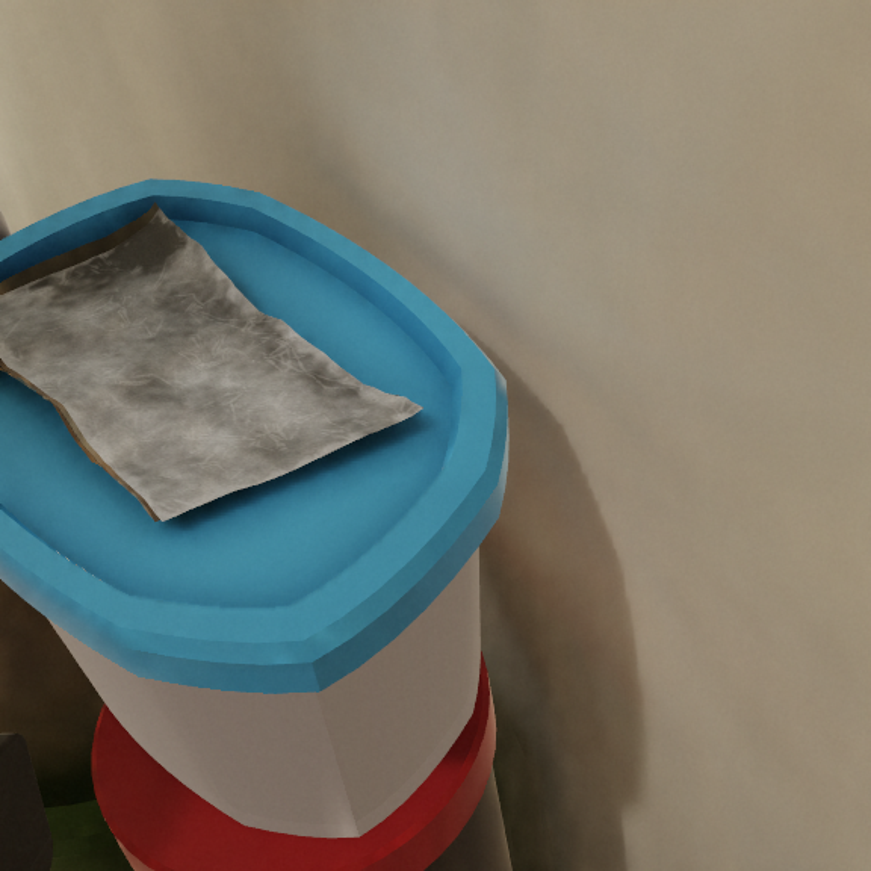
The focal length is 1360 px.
- Which one's nearer to the gripper jaws — pixel [551, 333] or pixel [171, 269]?
[A] pixel [171, 269]
[B] pixel [551, 333]
- B
- What's the z-distance of the grey rectangular sheet located at [145, 381] from the camera?
[A] 10.9 in
[B] 20.4 in
- A
- Could you estimate how far pixel [859, 719] is from the fingertips of the gripper?
[A] 3.9 in
[B] 5.8 in
- B
- Is the grey rectangular sheet located at [145, 381] sitting left or right of the fingertips?
[A] right
[B] left
- B
